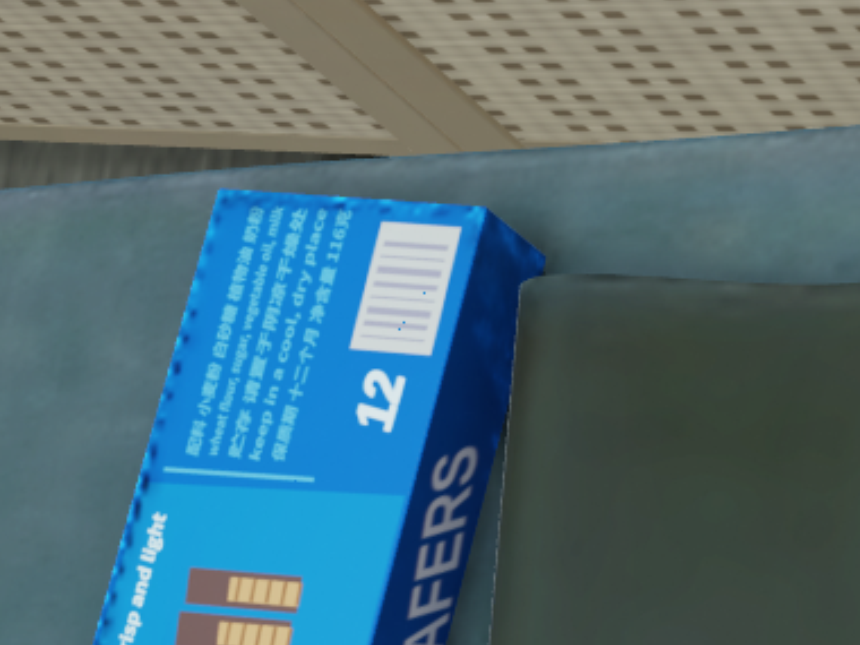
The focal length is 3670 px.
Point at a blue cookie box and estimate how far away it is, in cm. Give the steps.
Location: (313, 587)
Endpoints: (131, 506), (459, 591)
Size in pixels = √((459 - 131)² + (591 - 506)²) = 339 px
Real size ≈ 10.4 cm
Depth = focal length × real size / size in pixels = 3670 × 10.4 / 339 = 112.6 cm
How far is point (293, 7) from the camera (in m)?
1.80
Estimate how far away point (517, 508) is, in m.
1.06
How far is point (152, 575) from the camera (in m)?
1.09
